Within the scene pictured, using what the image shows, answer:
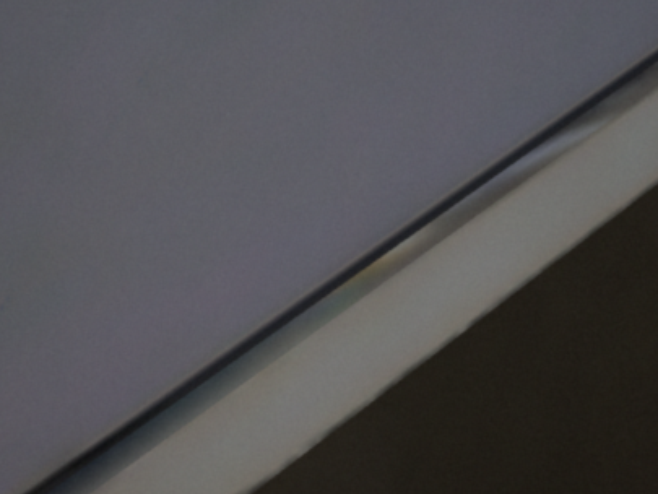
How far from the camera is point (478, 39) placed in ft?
1.141

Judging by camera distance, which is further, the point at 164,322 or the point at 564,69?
the point at 564,69

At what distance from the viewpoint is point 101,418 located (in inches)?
11.88

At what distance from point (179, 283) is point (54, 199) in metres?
0.028

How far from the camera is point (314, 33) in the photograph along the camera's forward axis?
322 millimetres

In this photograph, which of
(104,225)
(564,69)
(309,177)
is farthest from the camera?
(564,69)

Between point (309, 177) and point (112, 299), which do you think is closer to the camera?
point (112, 299)

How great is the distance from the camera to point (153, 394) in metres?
0.308

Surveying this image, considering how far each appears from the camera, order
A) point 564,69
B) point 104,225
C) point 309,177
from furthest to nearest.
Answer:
point 564,69 > point 309,177 > point 104,225

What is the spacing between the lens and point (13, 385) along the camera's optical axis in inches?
11.44

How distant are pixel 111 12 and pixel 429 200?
0.245ft

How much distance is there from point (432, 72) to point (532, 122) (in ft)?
0.089

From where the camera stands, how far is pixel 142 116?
301mm

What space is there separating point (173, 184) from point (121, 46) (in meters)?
0.024

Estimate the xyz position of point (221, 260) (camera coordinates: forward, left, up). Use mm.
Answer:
(314, 17, -2)

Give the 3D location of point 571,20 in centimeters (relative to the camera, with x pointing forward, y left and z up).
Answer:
(36.3, -4.5, 4.2)

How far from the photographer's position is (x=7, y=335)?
0.948 ft

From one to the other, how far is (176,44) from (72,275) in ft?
0.130

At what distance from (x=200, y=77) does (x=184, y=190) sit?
0.059 feet

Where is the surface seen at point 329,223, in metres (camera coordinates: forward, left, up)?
(0.329, 0.000, 0.004)

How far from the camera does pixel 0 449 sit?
11.43 inches

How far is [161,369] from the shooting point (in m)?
0.308
